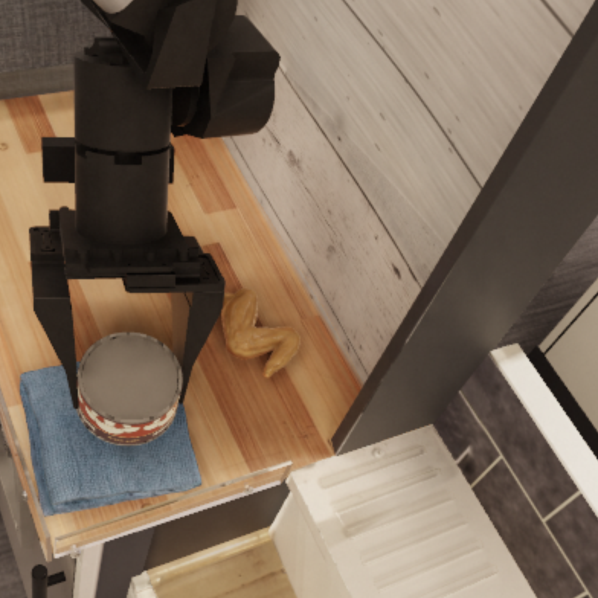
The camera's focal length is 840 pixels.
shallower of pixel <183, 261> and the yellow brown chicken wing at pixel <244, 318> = pixel <183, 261>
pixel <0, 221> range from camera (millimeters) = 642
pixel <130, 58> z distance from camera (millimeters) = 456
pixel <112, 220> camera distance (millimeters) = 499
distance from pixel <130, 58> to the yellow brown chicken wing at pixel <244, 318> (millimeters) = 221
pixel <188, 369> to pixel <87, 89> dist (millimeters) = 178
